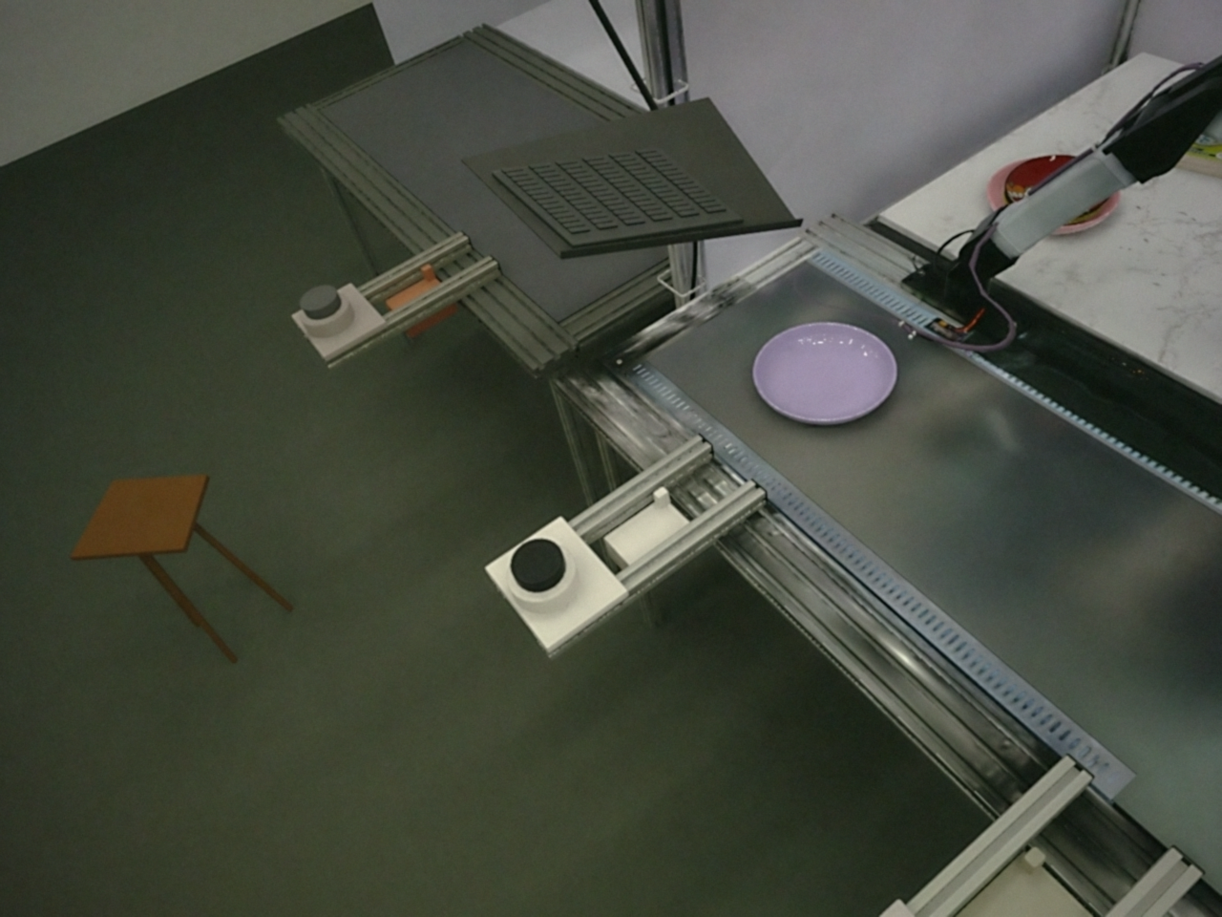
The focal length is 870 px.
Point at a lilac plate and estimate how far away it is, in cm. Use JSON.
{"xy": [865, 369], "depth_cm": 126.3}
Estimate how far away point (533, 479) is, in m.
2.26
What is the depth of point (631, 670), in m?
1.87
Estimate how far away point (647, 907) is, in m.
1.57
